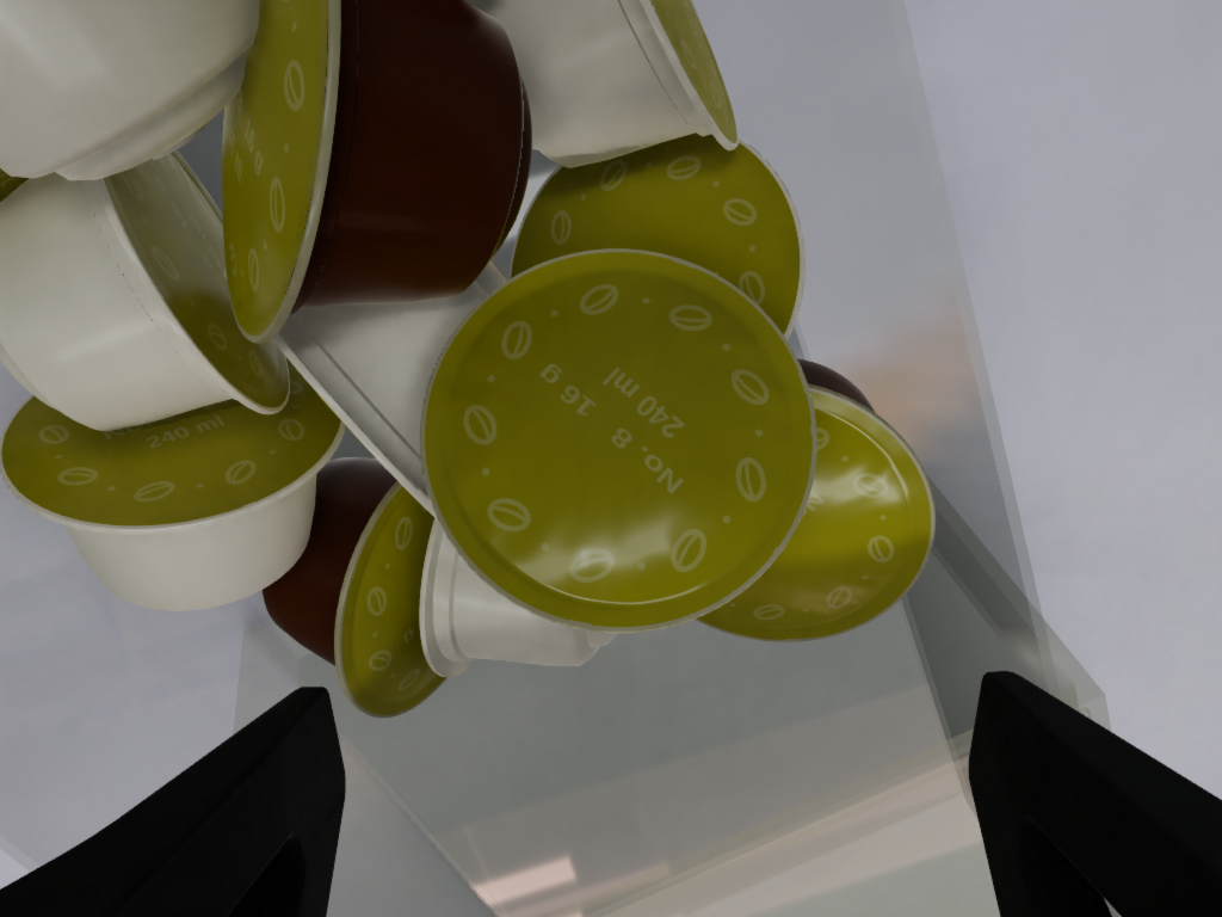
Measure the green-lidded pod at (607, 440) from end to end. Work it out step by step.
True size ≈ 5.6 cm
Opposite edges: (420, 440), (817, 440)
Apparent size = 817 − 420 = 397 px
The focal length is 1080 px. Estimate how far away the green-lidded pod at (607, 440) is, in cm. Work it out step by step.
Depth = focal length × true size ÷ apparent size = 1080 × 5.6 ÷ 397 = 15.2 cm
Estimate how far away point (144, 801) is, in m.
0.083
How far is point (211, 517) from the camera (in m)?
0.168
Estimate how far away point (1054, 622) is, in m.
0.324
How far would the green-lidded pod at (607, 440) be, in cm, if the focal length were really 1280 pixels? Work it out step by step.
Depth = focal length × true size ÷ apparent size = 1280 × 5.6 ÷ 397 = 18.1 cm
